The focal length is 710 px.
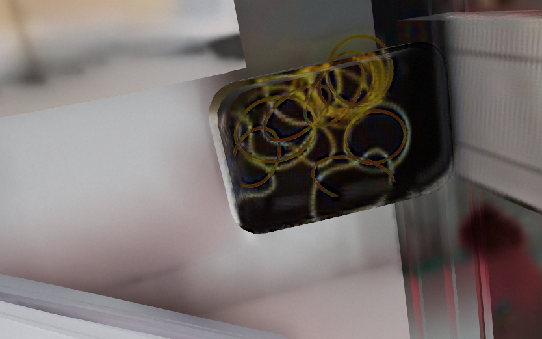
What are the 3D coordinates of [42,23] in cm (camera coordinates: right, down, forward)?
(-7.7, -4.9, 23.7)

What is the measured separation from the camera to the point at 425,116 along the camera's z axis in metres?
0.294

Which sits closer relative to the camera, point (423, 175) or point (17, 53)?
point (17, 53)

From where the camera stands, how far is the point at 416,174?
30.0 cm

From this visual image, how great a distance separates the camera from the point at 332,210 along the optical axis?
28.4 cm

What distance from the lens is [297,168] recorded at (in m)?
0.291

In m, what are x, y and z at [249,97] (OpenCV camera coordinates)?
(-0.009, -0.028, 0.280)

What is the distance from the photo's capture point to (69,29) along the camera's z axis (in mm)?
239

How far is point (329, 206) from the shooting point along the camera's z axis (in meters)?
0.287

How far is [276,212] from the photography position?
0.936ft

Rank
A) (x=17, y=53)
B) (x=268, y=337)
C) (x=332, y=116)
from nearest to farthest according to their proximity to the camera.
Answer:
(x=17, y=53) < (x=332, y=116) < (x=268, y=337)

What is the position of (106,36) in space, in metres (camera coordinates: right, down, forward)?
(-0.057, -0.046, 0.243)

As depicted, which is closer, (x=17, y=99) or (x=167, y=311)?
(x=17, y=99)

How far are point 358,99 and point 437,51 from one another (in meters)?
0.037

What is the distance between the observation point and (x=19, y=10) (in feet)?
0.767

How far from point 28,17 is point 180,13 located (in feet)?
0.168

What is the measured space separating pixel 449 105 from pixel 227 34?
9.6 centimetres

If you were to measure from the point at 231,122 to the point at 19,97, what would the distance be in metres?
0.081

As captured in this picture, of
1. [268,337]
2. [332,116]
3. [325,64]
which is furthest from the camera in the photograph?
[268,337]

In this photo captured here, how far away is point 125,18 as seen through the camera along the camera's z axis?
243mm

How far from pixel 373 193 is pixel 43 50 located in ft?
0.462

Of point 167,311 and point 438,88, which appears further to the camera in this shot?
point 167,311

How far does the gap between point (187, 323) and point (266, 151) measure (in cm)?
8.1
